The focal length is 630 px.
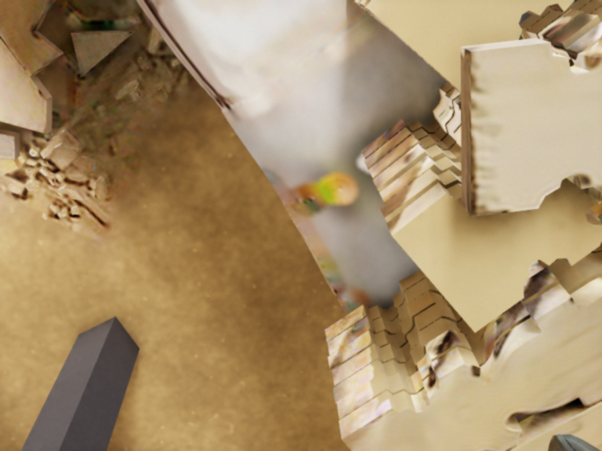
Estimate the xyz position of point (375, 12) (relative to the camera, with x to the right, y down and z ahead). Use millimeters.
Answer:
(31, -89, 265)

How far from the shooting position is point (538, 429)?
0.318 metres

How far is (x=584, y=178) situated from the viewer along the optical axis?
0.247 m

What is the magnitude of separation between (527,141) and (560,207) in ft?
0.142

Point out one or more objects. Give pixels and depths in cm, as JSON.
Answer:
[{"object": "brown stepped block", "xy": [419, 134], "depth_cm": 32.8}]

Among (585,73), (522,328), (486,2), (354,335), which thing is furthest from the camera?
(354,335)

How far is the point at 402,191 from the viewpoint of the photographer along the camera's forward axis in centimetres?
28.7

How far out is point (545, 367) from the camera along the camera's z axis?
0.982 feet

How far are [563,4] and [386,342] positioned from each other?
0.632 feet

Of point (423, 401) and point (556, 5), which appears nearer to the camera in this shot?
point (556, 5)

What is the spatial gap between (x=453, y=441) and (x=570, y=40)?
0.197 metres

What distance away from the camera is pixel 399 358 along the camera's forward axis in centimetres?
34.6

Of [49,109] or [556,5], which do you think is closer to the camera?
[556,5]

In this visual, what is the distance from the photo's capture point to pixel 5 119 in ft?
1.661

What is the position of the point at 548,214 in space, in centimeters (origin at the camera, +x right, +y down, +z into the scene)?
(10.4, -0.4, 26.7)

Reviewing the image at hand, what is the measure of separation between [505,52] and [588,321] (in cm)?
13.7

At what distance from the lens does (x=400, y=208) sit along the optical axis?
0.909 feet

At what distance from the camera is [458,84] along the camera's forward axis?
0.913 feet
